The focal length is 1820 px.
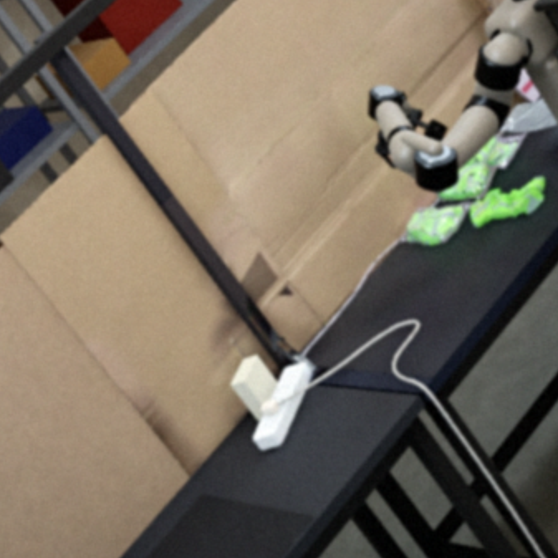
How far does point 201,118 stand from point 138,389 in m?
0.623

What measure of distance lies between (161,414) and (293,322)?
403mm

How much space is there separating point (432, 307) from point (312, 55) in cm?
68.7

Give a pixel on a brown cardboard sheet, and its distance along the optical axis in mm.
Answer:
[95,224], 3872 mm

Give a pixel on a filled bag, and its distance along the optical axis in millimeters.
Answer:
(446, 217), 4193 millimeters

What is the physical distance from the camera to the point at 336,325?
4.183 metres

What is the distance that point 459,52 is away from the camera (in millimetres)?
4482

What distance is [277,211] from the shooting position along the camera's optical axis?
4176 mm

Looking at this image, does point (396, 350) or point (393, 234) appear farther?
point (393, 234)

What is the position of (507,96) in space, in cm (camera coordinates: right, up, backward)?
(47.2, 37.6, -373.5)

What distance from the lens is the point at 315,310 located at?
166.19 inches

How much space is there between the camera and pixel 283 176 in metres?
4.190

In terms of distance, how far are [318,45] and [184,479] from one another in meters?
1.058

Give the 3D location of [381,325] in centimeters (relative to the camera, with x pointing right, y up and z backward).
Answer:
(22.9, -10.3, -405.6)

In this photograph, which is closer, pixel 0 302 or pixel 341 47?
pixel 0 302

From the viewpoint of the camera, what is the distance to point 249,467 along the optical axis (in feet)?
12.788

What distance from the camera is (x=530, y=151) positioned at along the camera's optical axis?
4.312 metres

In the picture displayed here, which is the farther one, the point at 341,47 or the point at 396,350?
the point at 341,47

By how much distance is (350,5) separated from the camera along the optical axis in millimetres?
4293

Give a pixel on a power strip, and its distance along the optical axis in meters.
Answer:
(272, 421), 3.920 meters
